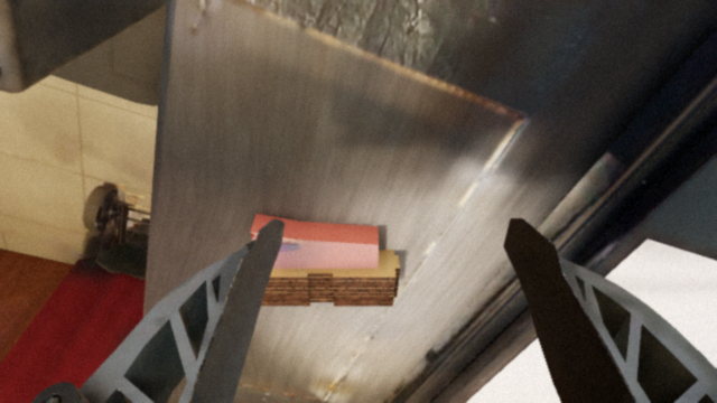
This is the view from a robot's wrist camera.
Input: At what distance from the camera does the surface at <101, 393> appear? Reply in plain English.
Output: The depth is 76 millimeters.
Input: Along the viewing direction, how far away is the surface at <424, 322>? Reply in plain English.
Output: Close to 283 millimeters.
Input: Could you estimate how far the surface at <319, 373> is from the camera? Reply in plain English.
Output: Looks like 327 millimeters.
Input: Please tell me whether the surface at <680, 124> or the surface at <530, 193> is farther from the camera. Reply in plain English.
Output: the surface at <530, 193>
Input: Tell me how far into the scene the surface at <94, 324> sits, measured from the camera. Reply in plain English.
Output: 1153 millimeters.
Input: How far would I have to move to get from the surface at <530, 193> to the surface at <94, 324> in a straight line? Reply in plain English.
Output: 1322 millimeters or so.
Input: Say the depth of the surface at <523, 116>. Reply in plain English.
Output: 185 millimeters or so.
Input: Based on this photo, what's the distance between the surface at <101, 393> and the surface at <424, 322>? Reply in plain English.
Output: 234 millimeters
